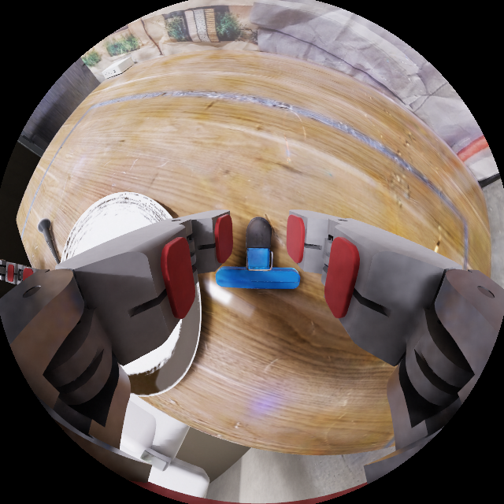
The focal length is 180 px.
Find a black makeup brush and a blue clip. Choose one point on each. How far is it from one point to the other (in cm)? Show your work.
Black makeup brush: at (51, 244), depth ~ 17.6 cm
Blue clip: at (261, 270), depth ~ 15.7 cm
Gap across the image ~ 37.4 cm
Depth gap = 17.6 - 15.7 = 1.9 cm
Total distance = sqrt(gap across the image**2 + depth gap**2) = sqrt(37.4**2 + 1.9**2) = 37.4 cm
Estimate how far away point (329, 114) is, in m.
0.21
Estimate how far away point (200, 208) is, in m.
0.19
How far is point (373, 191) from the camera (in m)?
0.18
